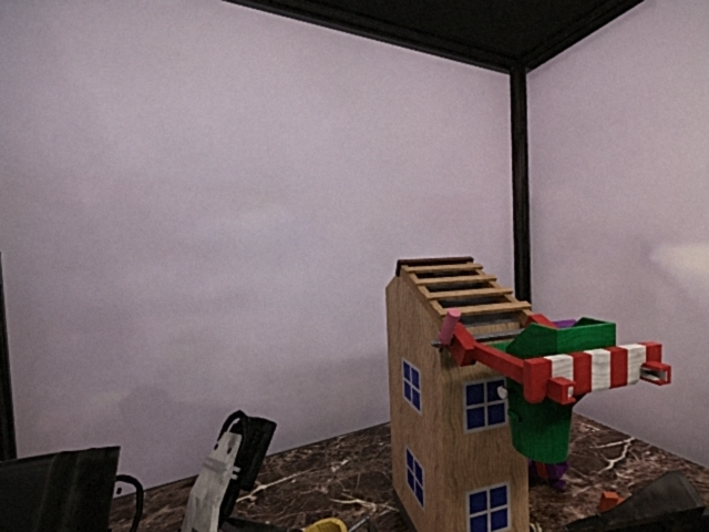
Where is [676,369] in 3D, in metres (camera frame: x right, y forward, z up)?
(0.674, 0.667, -0.217)

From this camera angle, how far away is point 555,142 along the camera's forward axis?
88.2 centimetres

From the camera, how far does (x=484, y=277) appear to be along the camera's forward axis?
43.4 centimetres

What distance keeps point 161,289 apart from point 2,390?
0.888 feet

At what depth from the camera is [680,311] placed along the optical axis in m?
0.656

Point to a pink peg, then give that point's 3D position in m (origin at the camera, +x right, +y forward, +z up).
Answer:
(444,333), at (0.089, 0.315, -0.066)

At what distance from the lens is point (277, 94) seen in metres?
0.699

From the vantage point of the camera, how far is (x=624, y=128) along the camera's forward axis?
73.2 centimetres

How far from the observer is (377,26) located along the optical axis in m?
0.741

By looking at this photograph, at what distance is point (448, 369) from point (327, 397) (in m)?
0.470

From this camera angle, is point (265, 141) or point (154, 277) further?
point (265, 141)

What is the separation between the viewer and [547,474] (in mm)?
541

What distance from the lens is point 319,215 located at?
2.432ft

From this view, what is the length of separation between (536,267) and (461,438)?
745mm

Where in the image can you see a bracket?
(657,376)

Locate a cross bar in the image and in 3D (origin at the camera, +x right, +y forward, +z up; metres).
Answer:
(594,376), at (0.182, 0.241, -0.083)

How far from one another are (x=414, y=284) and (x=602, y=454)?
58.5cm

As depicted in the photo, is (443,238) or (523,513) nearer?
(523,513)

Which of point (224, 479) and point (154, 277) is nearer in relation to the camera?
point (224, 479)

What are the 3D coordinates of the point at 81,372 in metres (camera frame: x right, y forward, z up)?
(-0.490, 0.571, -0.192)
